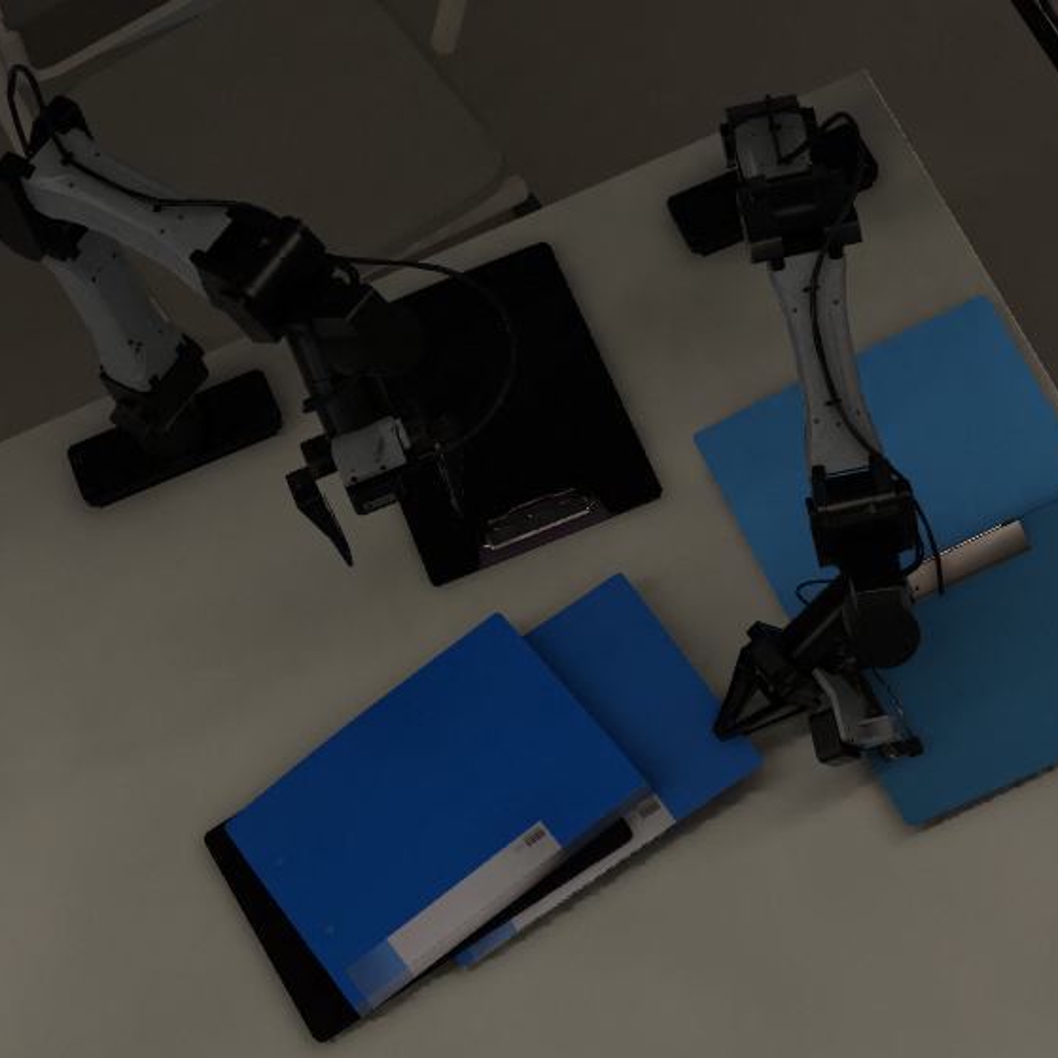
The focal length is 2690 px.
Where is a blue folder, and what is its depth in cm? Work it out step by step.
Position in the image: (447, 752)
Edge pixels: (289, 921), (575, 700)
Apparent size = √((575 - 289)² + (921 - 700)²) = 361 px
Actual size ≈ 30.4 cm
Depth = focal length × actual size / apparent size = 2690 × 30.4 / 361 = 226.5 cm
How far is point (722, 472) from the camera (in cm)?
246.3
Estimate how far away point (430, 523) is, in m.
2.471
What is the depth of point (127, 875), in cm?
233.7
